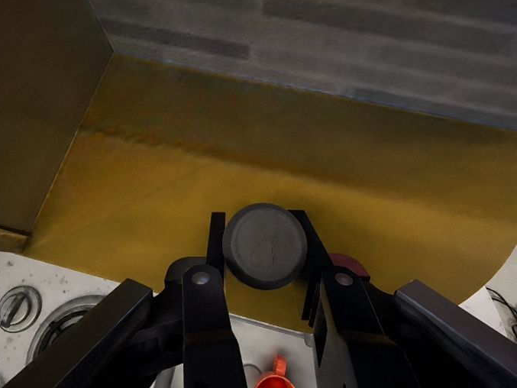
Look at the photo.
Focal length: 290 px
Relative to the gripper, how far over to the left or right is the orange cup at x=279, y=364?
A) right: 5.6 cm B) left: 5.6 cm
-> A
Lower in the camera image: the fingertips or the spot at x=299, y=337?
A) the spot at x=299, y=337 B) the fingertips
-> A
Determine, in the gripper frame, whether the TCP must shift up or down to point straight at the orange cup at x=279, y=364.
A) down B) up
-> A
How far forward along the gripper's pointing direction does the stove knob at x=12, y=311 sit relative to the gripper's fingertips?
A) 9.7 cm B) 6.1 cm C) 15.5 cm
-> C
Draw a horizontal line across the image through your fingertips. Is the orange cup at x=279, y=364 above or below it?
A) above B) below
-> B
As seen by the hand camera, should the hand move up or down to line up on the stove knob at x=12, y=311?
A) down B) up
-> A
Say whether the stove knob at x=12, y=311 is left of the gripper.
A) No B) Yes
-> B
